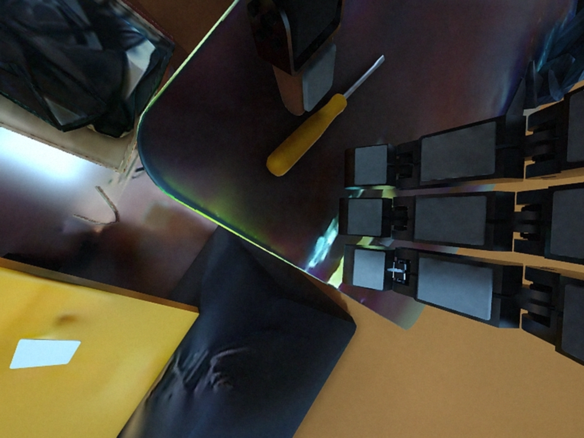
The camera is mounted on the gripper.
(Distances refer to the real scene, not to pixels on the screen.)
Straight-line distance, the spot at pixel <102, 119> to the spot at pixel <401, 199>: 18.1 inches.
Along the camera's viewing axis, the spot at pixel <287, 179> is 5.6 inches out.
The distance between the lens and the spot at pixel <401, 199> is 5.5 inches.
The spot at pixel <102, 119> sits 12.9 inches from the camera.
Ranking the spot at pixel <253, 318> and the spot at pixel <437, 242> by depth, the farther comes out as the spot at pixel <253, 318>.
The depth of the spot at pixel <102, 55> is 12.0 inches.
